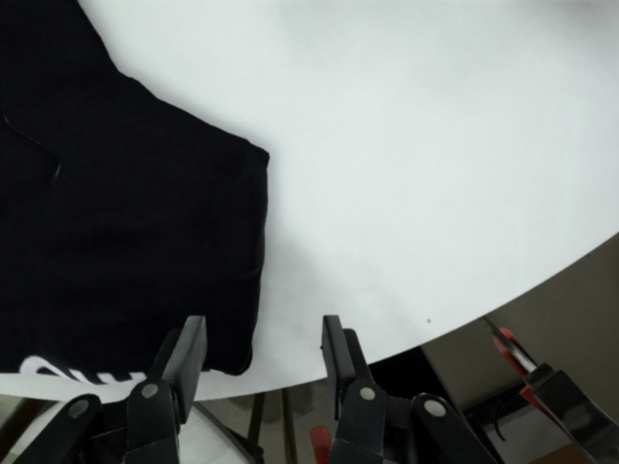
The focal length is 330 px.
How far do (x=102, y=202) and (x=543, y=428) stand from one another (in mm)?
1594

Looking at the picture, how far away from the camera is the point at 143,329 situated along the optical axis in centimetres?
19.6

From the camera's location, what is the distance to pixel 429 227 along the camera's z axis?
8.66 inches

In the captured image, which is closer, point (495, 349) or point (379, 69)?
point (379, 69)

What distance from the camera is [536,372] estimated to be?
21.9 centimetres

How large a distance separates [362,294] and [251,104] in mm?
143

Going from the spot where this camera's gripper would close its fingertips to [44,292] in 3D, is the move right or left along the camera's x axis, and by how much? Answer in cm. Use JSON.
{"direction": "left", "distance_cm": 13.5}

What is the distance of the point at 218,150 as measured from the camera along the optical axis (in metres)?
0.173

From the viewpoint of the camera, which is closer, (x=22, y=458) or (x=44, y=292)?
(x=22, y=458)

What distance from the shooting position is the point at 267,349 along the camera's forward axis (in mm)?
246

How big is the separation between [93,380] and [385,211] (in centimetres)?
21.8

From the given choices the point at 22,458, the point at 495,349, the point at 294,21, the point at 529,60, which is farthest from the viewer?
the point at 495,349

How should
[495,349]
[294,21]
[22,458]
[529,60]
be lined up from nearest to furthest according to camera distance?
1. [22,458]
2. [294,21]
3. [529,60]
4. [495,349]

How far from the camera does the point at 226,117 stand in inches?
7.09

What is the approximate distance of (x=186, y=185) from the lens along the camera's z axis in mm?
173

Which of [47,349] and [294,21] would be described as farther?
[47,349]

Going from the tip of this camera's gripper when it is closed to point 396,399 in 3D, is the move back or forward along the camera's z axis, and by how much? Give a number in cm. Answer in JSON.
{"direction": "back", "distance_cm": 4.1}

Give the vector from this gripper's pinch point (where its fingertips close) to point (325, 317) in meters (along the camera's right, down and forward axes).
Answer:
(0.027, -0.006, -0.008)

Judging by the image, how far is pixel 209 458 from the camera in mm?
723

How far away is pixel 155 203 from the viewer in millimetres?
175

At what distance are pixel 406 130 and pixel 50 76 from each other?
18.6 cm

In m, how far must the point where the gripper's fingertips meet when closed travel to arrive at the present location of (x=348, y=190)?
0.097

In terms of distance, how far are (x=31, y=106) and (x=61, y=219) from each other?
2.26 inches

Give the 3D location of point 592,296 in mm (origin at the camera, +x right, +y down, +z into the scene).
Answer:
(897, 207, 1161)

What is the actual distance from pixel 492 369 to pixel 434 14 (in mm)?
1361

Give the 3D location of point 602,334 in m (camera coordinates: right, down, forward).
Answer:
(0.979, 0.347, 1.229)

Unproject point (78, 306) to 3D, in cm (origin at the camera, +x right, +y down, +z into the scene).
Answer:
(-13.7, 4.4, 18.4)
